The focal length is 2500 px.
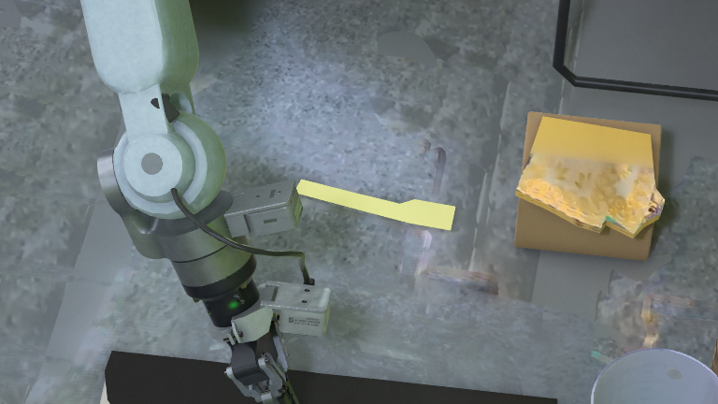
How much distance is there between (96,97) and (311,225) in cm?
28.4

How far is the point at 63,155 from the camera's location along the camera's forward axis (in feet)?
8.49

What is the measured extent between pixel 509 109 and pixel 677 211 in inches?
8.43

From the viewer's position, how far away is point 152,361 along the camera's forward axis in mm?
2422

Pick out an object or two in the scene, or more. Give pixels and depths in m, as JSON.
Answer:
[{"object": "yellow slab", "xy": [591, 176], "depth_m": 2.460}, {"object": "yellow strip", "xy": [442, 219], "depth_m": 2.536}]

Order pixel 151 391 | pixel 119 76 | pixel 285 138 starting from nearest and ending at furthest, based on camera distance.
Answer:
pixel 119 76, pixel 151 391, pixel 285 138

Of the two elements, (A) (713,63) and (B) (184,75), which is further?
(A) (713,63)

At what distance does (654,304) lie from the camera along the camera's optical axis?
2.48 m

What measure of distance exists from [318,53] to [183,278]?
1.804 feet

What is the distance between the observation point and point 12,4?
2715mm

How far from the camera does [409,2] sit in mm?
2721

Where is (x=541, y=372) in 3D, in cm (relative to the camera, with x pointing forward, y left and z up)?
(242.6, -17.8, -16.6)

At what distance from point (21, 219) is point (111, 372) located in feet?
0.74

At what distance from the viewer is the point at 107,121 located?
8.582 ft

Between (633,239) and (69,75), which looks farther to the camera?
(69,75)

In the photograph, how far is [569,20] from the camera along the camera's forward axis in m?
2.71

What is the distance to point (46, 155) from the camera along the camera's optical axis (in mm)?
2587

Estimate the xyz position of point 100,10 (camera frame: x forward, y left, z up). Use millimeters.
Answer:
(2122, 220, 162)
